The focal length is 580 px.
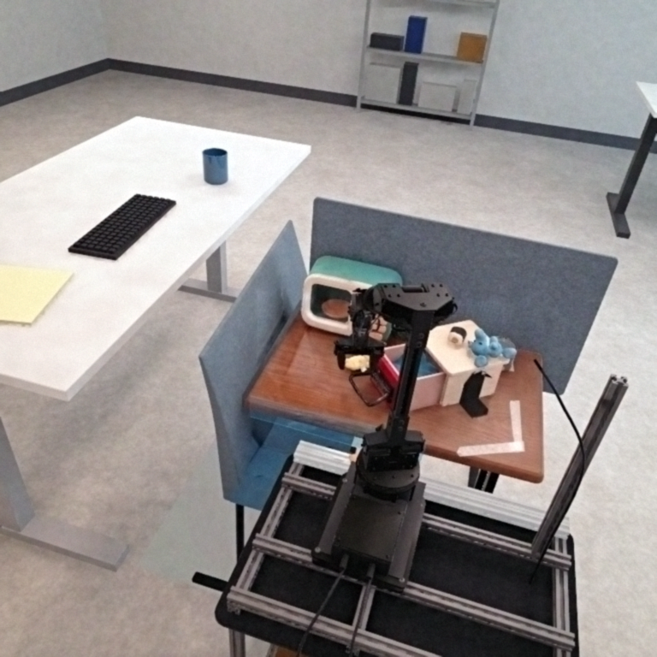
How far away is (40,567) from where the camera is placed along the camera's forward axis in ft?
5.08

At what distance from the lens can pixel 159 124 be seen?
7.625 feet

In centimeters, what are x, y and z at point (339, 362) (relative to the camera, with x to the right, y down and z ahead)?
(2.1, 6.6, 113.7)

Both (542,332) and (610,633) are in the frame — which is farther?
(610,633)

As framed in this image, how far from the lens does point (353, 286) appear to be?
1290 millimetres

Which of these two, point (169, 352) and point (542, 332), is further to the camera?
point (169, 352)

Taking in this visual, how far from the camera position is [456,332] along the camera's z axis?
1.20m

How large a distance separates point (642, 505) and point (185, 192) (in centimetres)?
175.5

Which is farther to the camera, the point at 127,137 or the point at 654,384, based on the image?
the point at 654,384

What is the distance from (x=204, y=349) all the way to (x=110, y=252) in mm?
539

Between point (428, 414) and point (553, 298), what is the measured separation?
15.76 inches

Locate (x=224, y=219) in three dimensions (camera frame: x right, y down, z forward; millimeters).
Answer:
(-300, -315, 1684)

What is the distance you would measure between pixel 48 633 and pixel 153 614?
0.806 feet

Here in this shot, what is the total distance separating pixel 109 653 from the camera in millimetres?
1388

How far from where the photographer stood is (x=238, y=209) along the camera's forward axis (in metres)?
1.75

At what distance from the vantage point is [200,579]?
1537 mm

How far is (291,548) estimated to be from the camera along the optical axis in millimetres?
907
